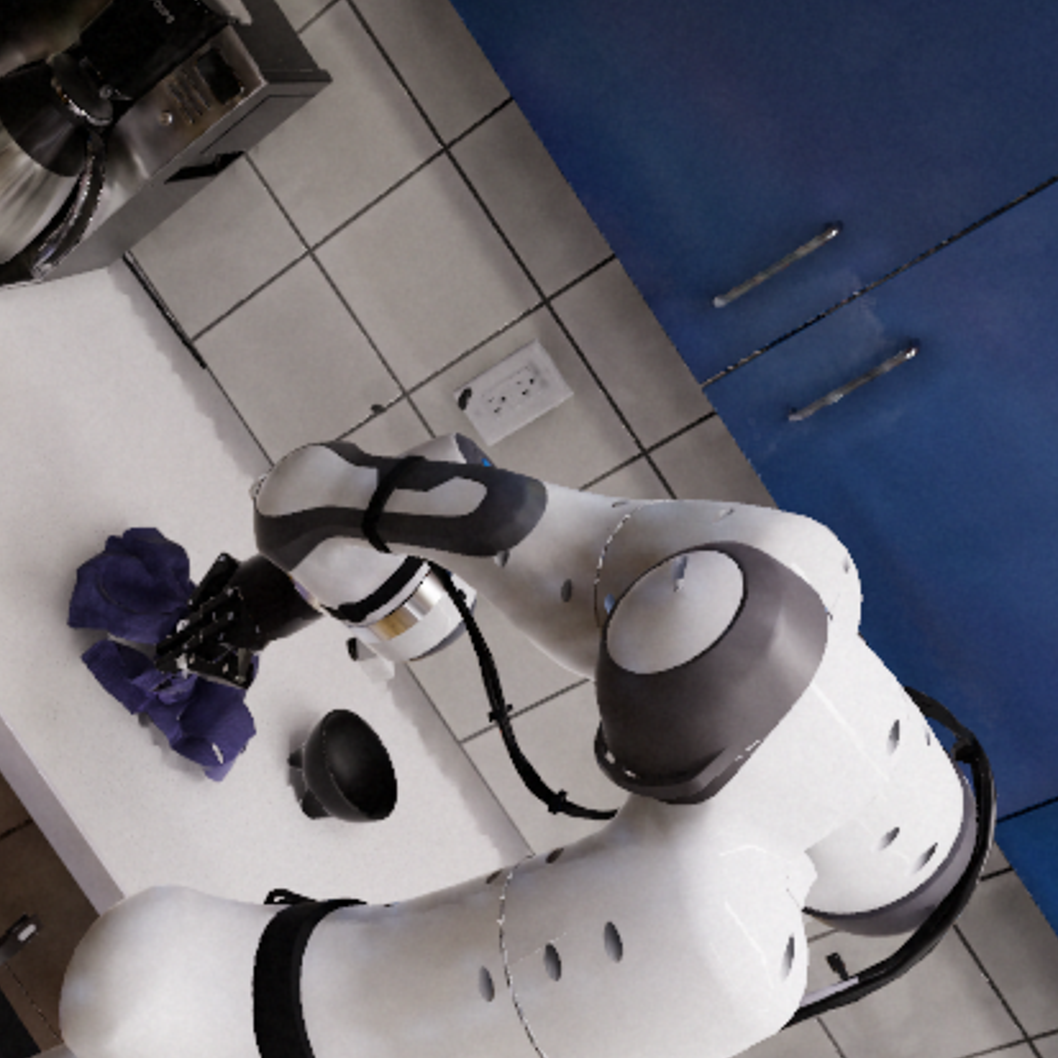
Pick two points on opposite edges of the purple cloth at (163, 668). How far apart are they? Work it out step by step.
Actual size ≈ 25.4 cm
Edges: (105, 542), (216, 783)
Size in pixels = √((216 − 105)² + (783 − 542)²) = 265 px
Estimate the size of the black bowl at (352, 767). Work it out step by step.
Actual size ≈ 11.3 cm
Edges: (326, 714), (357, 824)
Size in pixels = √((357 − 326)² + (824 − 714)²) = 114 px
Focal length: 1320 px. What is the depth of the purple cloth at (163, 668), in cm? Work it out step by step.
Distance = focal length × actual size / size in pixels = 1320 × 25.4 / 265 = 126.5 cm
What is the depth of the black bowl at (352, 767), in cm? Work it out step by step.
Distance = focal length × actual size / size in pixels = 1320 × 11.3 / 114 = 130.8 cm
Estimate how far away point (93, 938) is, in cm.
65.9
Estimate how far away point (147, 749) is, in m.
1.208
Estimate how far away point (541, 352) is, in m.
1.476
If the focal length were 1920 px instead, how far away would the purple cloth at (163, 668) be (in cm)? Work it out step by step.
Distance = focal length × actual size / size in pixels = 1920 × 25.4 / 265 = 184.0 cm
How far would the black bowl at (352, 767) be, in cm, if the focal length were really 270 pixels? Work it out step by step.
Distance = focal length × actual size / size in pixels = 270 × 11.3 / 114 = 26.8 cm
